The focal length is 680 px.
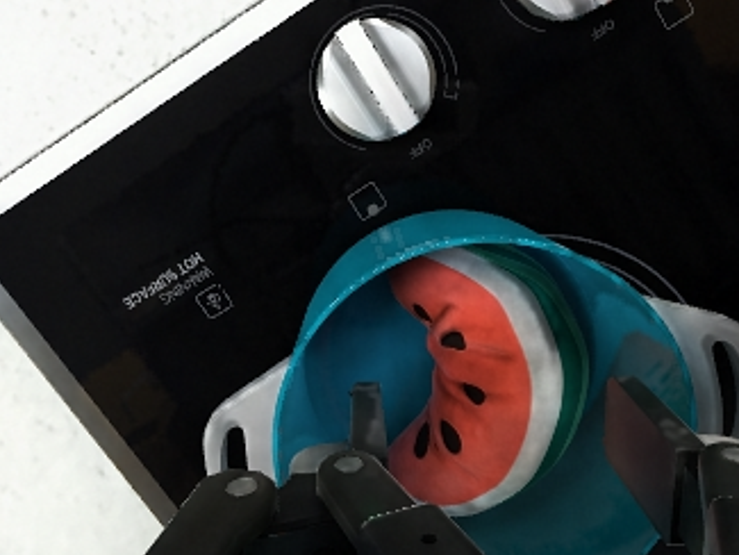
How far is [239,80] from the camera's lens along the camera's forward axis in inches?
9.28

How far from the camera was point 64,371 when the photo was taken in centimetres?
25.9

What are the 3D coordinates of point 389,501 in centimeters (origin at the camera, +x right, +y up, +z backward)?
(0.3, -3.6, -10.9)

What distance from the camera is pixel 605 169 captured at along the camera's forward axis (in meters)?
0.246

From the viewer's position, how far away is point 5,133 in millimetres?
242

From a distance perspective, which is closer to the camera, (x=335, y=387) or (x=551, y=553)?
(x=551, y=553)

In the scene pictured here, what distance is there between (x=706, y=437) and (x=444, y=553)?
2.97 inches

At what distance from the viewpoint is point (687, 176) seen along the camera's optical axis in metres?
0.247

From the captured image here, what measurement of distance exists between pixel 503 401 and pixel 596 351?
0.054 meters

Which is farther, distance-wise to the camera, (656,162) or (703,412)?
(656,162)

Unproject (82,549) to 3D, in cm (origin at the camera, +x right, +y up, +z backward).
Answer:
(-11.8, -11.2, -28.2)

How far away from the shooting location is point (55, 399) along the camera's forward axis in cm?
26.6

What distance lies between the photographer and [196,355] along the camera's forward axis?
0.258 meters

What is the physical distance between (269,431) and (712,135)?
187 millimetres

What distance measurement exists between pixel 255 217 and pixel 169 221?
3.2cm

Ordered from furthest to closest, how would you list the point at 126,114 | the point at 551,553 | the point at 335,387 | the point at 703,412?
the point at 335,387, the point at 126,114, the point at 551,553, the point at 703,412

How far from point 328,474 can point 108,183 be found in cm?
16.6

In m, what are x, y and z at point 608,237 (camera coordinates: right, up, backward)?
(0.088, 0.015, -0.252)

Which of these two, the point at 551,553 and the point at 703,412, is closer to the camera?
the point at 703,412

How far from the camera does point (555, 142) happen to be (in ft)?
0.798

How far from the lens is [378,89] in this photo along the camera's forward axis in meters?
0.218

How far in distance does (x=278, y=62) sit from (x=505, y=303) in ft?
0.376

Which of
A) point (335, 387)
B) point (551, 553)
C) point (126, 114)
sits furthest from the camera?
point (335, 387)
